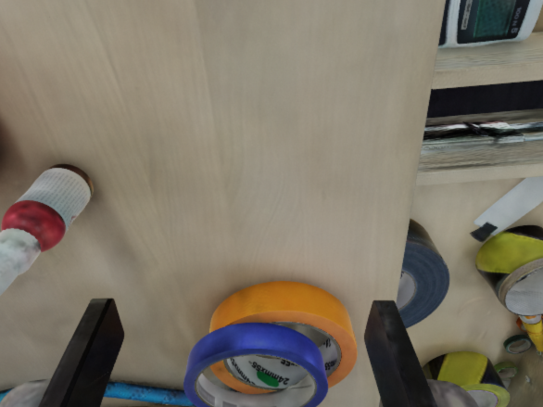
- right of the claw: the orange tape roll at pixel 322,310? Answer yes or no.
- yes
- Estimate the straight-line distance from the gripper tips to the yellow black tape roll at pixel 514,268. Reply in plain English.
- Measured from the fingertips, the yellow black tape roll at pixel 514,268 is 375 mm away.
- the small bottle at pixel 44,210 less than 50 mm from the end effector fingertips
Answer yes or no.
- no
- Relative to the gripper, how far over to the left or right is the white strip at pixel 500,217? Reply in plain English.
- Laterally, the white strip at pixel 500,217 lies away from the gripper tips by 274 mm to the right.
